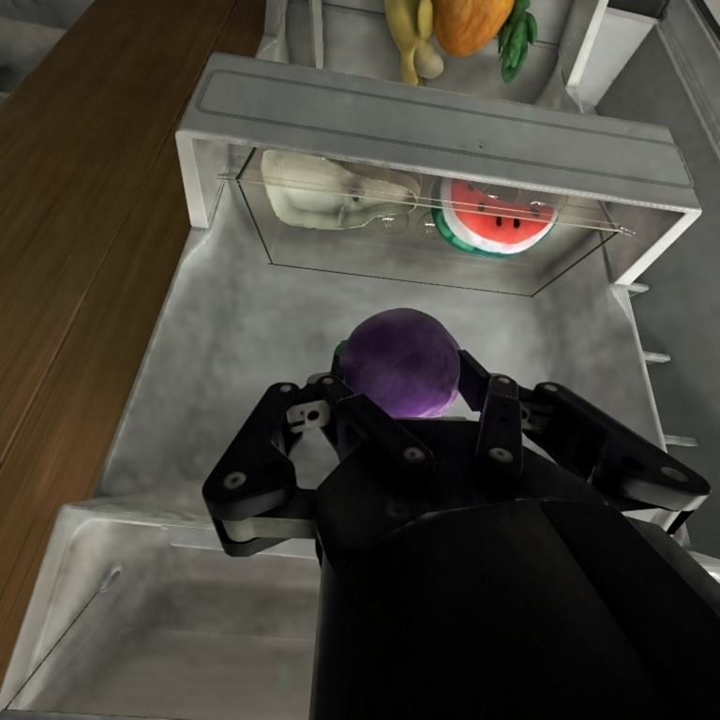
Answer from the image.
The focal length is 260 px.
**Question:** Please compare point (197,411) and the orange pineapple toy at (450,28) and say which is nearer to the camera.
**Answer:** point (197,411)

**Question:** How far into the scene is point (427,428), counting from the camera? Answer in centimeters. Number only.
**Answer:** 9.5

**Question:** Point (197,411) to the orange pineapple toy at (450,28), how far? Answer in centimeters. Number only.
**Answer:** 56.8

